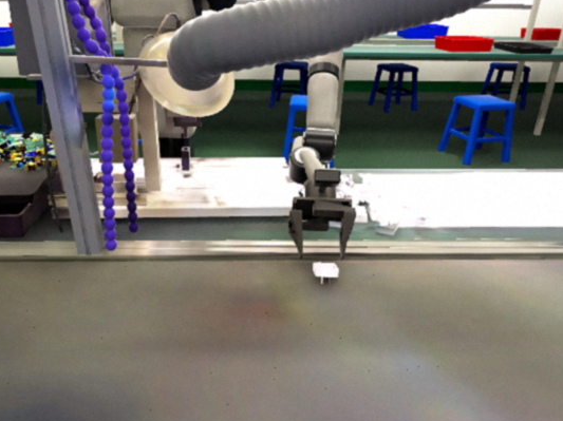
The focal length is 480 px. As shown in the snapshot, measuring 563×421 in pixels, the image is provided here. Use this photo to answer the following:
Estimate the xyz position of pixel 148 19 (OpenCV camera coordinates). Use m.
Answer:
(-0.312, -0.448, 1.113)

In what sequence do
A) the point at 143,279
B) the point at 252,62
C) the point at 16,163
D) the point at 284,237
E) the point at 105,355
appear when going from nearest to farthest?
the point at 105,355 → the point at 252,62 → the point at 143,279 → the point at 284,237 → the point at 16,163

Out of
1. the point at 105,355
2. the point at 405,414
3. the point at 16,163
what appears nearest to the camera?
the point at 405,414

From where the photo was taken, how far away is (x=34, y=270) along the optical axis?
31.64 inches

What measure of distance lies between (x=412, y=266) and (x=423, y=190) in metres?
0.361

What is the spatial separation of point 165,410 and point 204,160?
76.7 cm

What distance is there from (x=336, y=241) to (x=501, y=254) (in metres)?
0.303

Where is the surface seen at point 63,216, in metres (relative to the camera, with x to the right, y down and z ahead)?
(-0.438, 0.013, 0.946)

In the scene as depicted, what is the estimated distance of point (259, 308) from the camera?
2.446 ft

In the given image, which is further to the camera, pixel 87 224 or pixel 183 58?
pixel 87 224

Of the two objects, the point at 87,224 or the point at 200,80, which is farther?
the point at 87,224

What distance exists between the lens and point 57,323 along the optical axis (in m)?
0.685

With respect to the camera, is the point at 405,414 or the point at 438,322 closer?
the point at 405,414

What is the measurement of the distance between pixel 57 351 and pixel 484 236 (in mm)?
801

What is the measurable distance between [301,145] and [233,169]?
29.4 centimetres

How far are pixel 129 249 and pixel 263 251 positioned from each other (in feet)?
0.807

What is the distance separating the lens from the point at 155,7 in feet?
3.612

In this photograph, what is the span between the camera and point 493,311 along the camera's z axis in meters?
0.774

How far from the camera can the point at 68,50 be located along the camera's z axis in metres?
0.719

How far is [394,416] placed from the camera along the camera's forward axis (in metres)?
0.576

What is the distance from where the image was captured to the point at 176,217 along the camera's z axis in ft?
3.293

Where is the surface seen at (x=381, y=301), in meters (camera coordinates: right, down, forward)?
(0.158, 0.144, 0.782)

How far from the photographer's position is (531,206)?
3.731 feet
